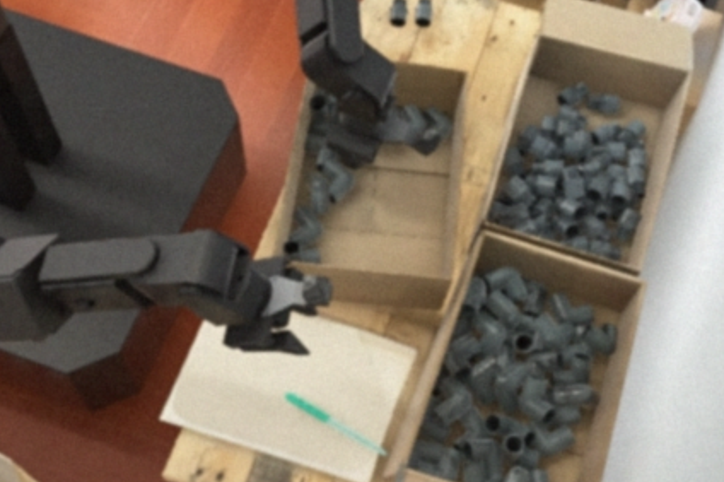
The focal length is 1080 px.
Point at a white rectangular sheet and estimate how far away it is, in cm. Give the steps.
Position in the image: (344, 383)
Opposite edges: (189, 351), (392, 417)
Span in pixels = √((392 - 189)² + (417 - 351)²) = 213 px
True span ≈ 27.0 cm
Distance = focal length × true span / span in pixels = 1080 × 27.0 / 213 = 136.9 cm
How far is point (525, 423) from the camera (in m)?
1.36
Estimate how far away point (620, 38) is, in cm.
154.8
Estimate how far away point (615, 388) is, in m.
1.30
